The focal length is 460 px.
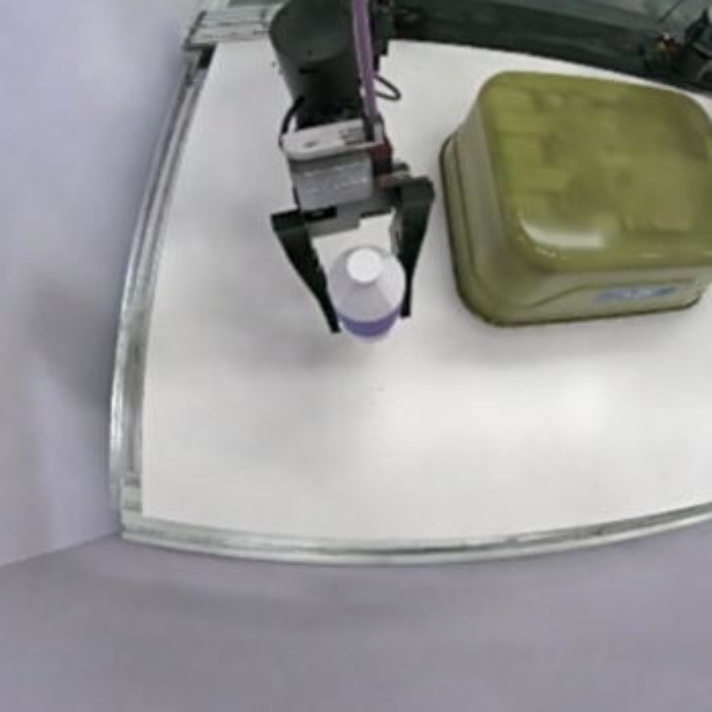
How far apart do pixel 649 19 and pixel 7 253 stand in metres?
1.115

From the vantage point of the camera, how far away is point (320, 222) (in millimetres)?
334

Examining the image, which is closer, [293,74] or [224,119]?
[293,74]

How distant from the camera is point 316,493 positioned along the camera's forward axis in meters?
0.505

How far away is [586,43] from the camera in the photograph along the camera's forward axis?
60.0 centimetres

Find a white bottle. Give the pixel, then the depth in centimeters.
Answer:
(373, 295), 27.5 centimeters

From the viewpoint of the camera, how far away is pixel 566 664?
227 mm

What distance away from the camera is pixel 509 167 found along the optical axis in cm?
39.5

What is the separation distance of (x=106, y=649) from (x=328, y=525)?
295 mm

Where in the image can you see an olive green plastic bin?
(666, 198)

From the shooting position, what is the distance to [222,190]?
570mm

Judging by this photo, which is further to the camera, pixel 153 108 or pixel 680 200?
pixel 153 108

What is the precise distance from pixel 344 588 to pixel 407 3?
84.7 centimetres

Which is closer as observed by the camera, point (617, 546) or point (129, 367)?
point (617, 546)

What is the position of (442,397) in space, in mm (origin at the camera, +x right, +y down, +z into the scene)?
(97, 48, 517)

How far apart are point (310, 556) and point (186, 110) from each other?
64.0cm

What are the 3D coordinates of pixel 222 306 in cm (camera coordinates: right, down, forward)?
(-16.2, -5.6, 54.4)

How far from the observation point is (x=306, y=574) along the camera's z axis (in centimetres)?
46.4

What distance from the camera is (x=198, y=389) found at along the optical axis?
52.8 cm
